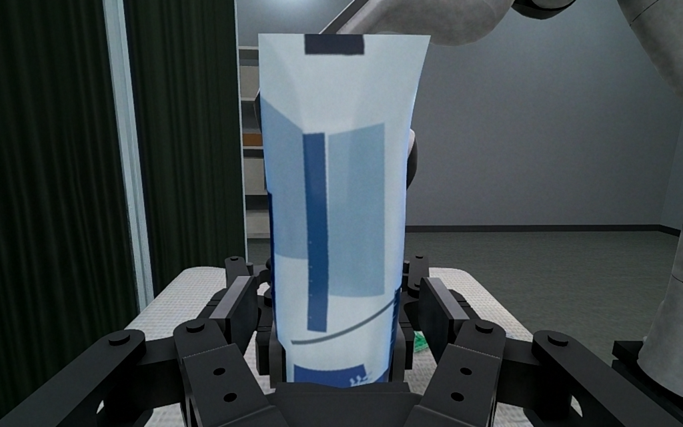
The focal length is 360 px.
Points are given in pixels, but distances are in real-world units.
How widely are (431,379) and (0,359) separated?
3.332 ft

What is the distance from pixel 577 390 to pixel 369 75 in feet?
0.333

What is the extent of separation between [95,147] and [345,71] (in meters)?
1.028

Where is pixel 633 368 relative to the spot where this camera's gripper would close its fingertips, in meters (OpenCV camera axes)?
(0.438, 0.197, 0.387)

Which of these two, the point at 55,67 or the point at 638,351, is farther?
the point at 55,67

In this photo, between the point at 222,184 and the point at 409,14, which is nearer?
the point at 409,14

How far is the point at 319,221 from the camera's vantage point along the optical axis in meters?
0.123

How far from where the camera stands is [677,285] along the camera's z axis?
477 mm

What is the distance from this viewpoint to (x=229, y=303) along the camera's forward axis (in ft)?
0.396

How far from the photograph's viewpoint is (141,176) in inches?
41.93

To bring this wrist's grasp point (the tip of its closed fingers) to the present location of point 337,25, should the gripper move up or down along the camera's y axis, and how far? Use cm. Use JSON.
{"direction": "up", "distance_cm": 22.5}

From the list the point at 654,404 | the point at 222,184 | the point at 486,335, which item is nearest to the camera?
the point at 654,404

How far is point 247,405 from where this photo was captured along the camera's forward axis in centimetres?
6.8

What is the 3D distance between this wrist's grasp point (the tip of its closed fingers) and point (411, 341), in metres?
0.036

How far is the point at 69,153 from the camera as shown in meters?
0.850

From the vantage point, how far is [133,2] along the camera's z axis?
991 mm

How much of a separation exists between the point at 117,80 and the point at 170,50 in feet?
0.773

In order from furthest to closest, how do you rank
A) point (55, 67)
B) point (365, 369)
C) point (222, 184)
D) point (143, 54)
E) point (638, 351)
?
point (222, 184) → point (143, 54) → point (55, 67) → point (638, 351) → point (365, 369)

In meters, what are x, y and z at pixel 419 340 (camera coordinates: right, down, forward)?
(0.130, 0.210, 0.594)

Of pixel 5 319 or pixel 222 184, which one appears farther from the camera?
pixel 222 184

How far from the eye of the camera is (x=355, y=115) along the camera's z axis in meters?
0.115

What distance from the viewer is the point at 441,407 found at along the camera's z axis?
0.068 metres

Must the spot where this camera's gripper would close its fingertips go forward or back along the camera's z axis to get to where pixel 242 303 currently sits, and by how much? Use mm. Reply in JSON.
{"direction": "back", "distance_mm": 25}

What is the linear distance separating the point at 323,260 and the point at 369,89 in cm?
5.9

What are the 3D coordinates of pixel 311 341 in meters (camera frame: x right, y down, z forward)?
(-0.011, 0.048, 0.136)

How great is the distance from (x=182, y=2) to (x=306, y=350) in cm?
134.2

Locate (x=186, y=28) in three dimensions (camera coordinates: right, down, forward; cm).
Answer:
(-50.7, -60.6, 117.5)
